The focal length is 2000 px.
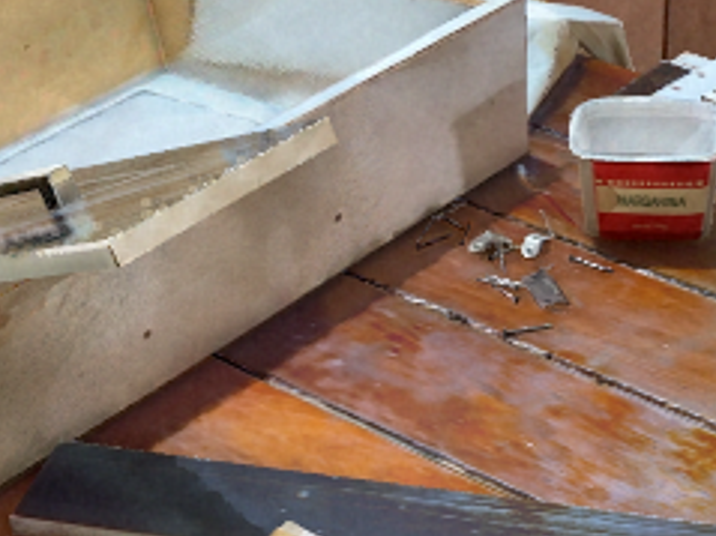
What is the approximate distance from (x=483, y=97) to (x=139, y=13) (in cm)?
35.6

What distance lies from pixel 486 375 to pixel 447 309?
0.266ft

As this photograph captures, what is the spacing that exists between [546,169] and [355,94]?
23.8cm

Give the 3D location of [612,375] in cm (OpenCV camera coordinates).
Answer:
(17.7, 7.5, 138.5)

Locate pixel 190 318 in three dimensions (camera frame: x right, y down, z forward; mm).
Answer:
(-117, 36, 1402)

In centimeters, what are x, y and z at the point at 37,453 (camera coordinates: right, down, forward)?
(-21.3, 12.3, 133.8)

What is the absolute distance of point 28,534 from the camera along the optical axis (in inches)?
50.20

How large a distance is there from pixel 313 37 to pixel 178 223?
0.624 m

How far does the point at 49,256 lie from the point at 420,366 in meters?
0.386

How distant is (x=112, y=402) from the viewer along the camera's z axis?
137.4cm

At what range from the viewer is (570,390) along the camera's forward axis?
1.374m

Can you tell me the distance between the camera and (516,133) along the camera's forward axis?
1.629 metres

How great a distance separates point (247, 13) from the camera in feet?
5.578

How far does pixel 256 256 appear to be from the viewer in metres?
1.432

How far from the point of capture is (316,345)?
1437 millimetres

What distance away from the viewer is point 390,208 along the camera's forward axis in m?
1.534

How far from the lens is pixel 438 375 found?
1397 mm
